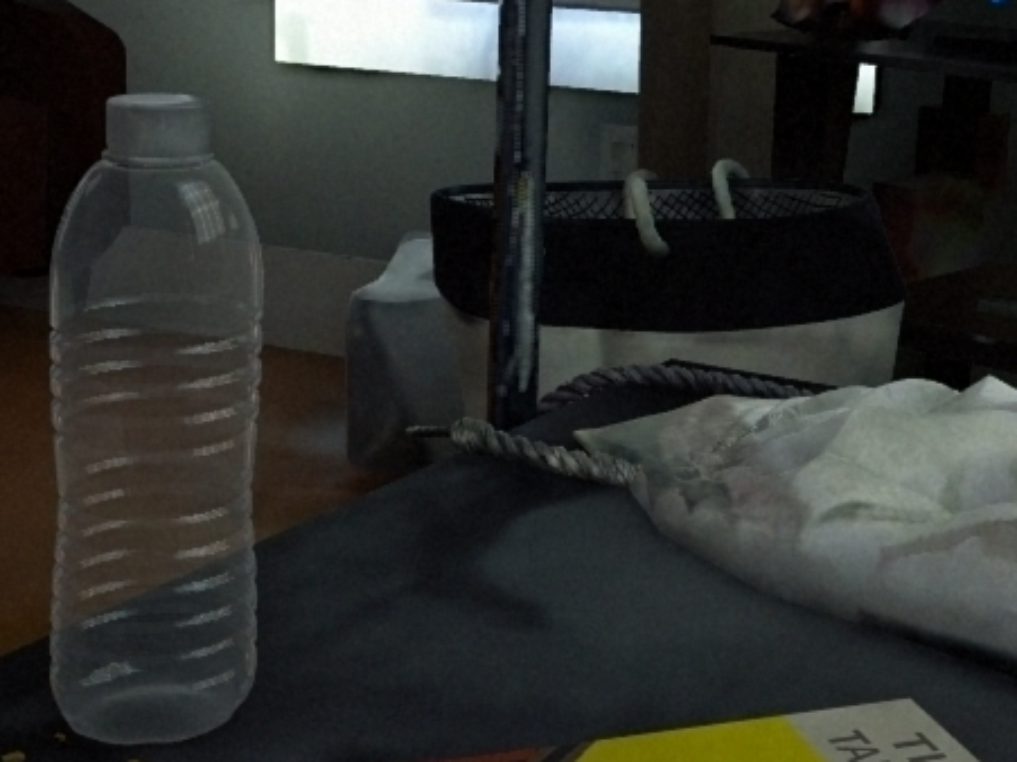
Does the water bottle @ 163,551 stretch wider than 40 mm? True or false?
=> true
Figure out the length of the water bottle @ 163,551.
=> My estimate is 174 mm.
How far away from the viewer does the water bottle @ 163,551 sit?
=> About 565 mm.
